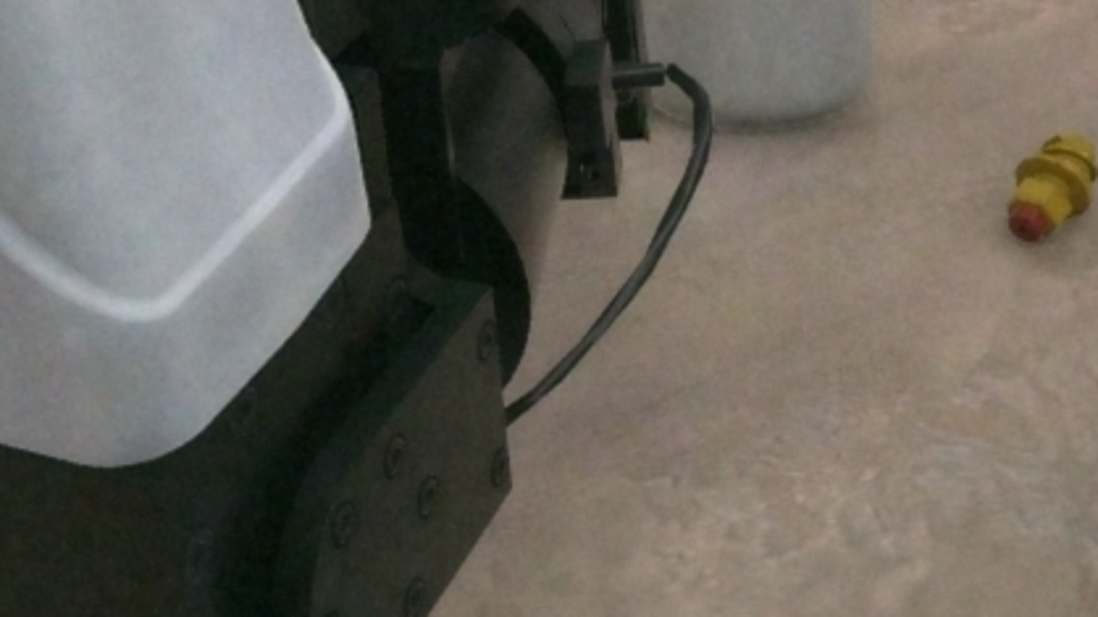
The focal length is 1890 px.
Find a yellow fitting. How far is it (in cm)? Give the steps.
Position in the image: (1046, 174)
Opposite edges: (1027, 156), (1074, 217)
Size in the image = √((1074 − 1027)² + (217 − 156)²) = 77 px
True size ≈ 2.1 cm
Distance from the camera = focal length × true size / size in the image = 1890 × 2.1 / 77 = 51.5 cm
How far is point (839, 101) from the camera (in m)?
0.560
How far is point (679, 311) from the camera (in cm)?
47.2
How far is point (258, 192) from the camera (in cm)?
21.1
